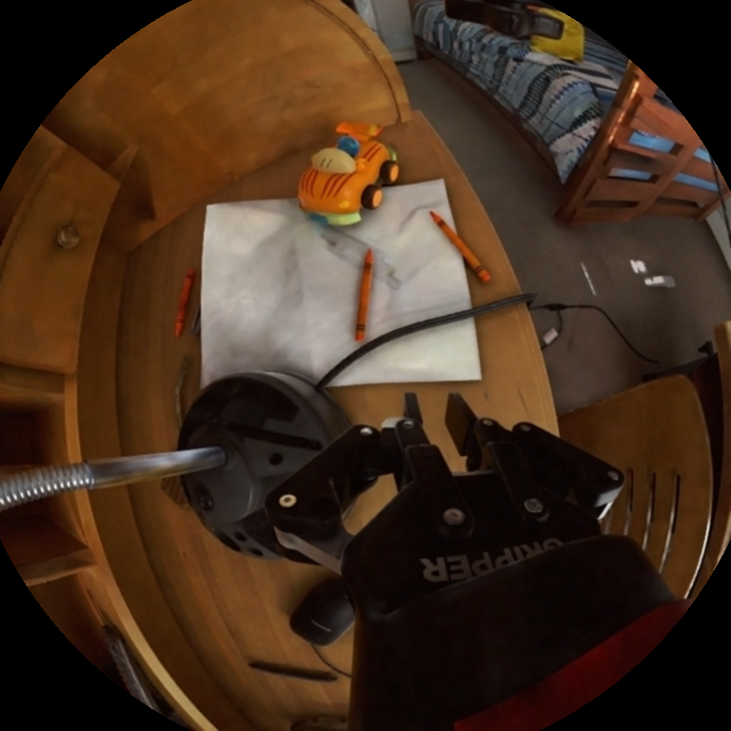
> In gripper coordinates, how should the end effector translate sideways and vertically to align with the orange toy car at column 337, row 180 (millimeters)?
left: 69 mm; up: 171 mm
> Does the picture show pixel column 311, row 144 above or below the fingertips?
above
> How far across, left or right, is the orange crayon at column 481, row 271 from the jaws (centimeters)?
right: 6.1 cm
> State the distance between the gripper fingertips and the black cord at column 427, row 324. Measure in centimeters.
7.7 cm
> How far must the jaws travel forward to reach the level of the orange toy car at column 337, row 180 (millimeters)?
115 mm
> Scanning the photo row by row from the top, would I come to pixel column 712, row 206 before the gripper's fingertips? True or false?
true
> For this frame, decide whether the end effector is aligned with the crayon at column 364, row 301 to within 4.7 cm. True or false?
false
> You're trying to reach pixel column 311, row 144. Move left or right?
left
